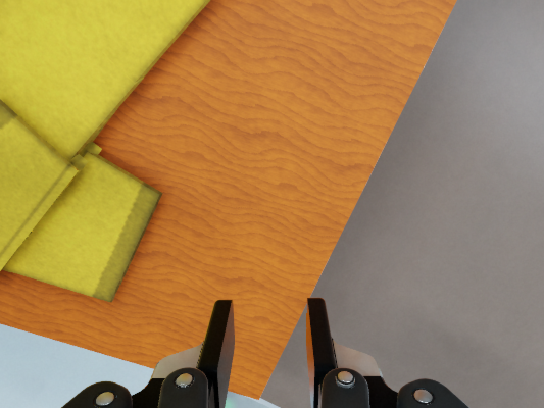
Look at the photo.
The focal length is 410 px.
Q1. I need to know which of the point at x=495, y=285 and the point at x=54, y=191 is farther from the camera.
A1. the point at x=495, y=285

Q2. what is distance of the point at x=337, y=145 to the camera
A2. 262 millimetres

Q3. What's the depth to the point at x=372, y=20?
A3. 235 millimetres

